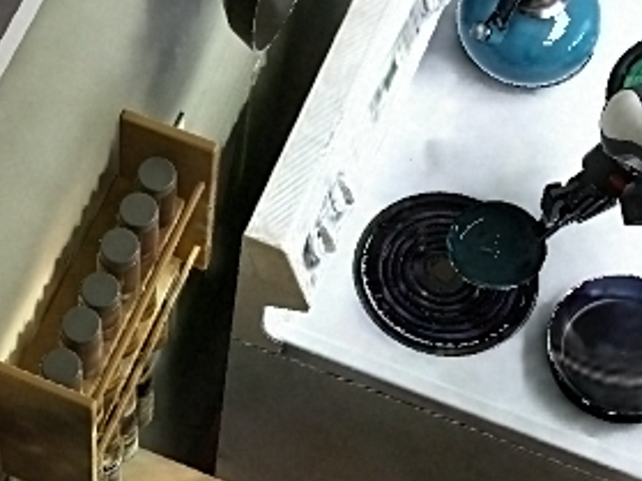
The blue kettle at (502, 26) closer than 20 feet to the lens? (Y/N)
Answer:
Y
Checking: how far is the black frying pan at (599, 337) from my camera right now in feet? Number only.
Answer:
10.0
The surface at (111, 360) and the surface at (376, 113): which one is nearer to the camera?
Answer:
surface at (111, 360)
